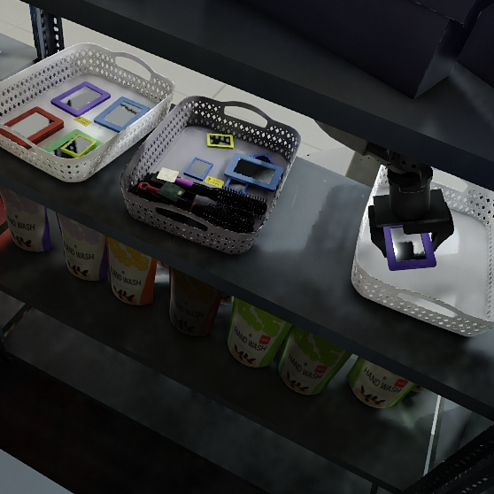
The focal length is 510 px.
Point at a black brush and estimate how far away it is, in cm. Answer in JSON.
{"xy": [256, 209], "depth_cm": 91.6}
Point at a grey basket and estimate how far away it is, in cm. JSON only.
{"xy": [196, 141], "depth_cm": 105.7}
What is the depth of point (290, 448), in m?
1.45
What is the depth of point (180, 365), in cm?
114.4
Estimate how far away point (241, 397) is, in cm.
111.9
